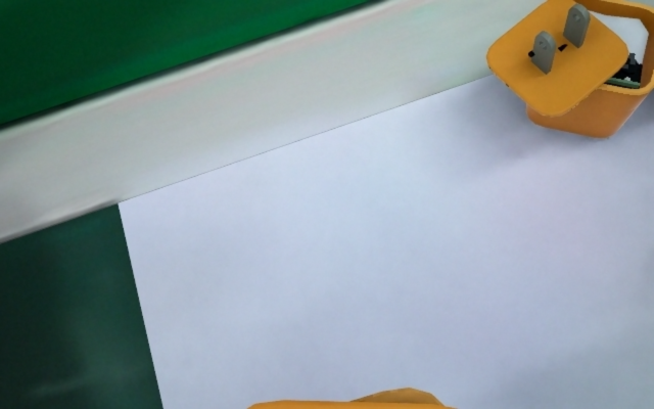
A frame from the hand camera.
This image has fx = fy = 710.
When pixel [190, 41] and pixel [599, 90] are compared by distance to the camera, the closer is pixel [599, 90].
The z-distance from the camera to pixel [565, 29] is twenty-one centimetres.
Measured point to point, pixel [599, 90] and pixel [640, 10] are three centimetres apart.
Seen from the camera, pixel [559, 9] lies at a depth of twenty-two centimetres.
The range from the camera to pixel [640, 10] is twenty-two centimetres.
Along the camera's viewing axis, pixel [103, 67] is twenty-eight centimetres out.
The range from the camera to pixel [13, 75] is twenty-eight centimetres.
